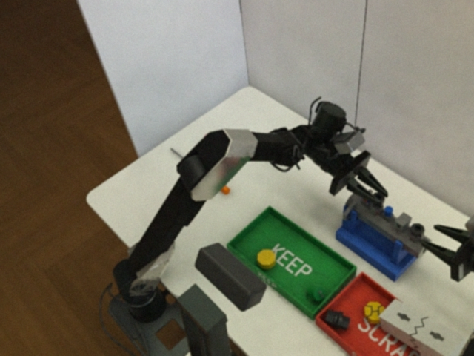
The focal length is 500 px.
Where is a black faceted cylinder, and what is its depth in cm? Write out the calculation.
Pixel: (332, 317)
Edges: (324, 315), (348, 324)
Size in pixels = √((348 - 324)² + (324 - 315)²) = 26 px
Actual size ≈ 4.9 cm
Distance = focal length · actual size / size in pixels = 500 · 4.9 / 26 = 94.2 cm
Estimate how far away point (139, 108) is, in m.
1.316
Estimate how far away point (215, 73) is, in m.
1.415
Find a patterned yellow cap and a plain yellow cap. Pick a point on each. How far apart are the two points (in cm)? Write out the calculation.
Patterned yellow cap: pixel (371, 314), depth ≈ 98.1 cm
Plain yellow cap: pixel (265, 261), depth ≈ 108.3 cm
Offset in the image plane ≈ 22.0 cm
Depth offset = 108.3 - 98.1 = 10.2 cm
Straight-line distance = √(offset in the image plane² + depth offset²) = √(22.0² + 10.2²) = 24.2 cm
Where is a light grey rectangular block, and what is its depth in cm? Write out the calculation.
Pixel: (398, 317)
Edges: (412, 347), (428, 317)
Size in pixels = √((428 - 412)² + (347 - 317)²) = 34 px
Actual size ≈ 6.4 cm
Distance = focal length · actual size / size in pixels = 500 · 6.4 / 34 = 94.1 cm
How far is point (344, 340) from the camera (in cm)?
95.0
